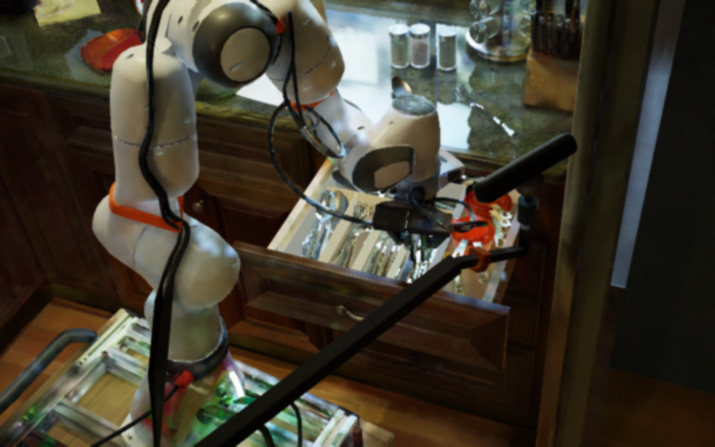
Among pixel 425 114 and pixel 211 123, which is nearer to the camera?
pixel 425 114

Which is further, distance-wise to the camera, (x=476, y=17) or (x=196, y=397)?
(x=476, y=17)

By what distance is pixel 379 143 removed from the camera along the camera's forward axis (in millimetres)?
1359

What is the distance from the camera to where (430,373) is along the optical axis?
219.7 centimetres

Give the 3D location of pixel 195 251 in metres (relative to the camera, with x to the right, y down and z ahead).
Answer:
(-0.219, 0.038, 1.162)

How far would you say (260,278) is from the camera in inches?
63.88

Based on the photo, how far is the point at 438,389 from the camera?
222.6 centimetres

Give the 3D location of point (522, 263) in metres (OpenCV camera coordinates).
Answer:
(0.350, 0.084, 1.826)

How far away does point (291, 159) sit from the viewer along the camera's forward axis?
74.11 inches

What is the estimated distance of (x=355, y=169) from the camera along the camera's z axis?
1363mm

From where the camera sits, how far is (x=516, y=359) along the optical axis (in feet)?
6.680

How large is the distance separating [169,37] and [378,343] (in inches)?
50.08

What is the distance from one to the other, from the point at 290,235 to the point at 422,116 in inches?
17.85

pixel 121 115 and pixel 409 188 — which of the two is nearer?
pixel 121 115

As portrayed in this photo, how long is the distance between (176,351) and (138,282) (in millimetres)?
1176

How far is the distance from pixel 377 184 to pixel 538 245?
1.762 ft

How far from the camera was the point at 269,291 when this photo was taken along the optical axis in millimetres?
1638
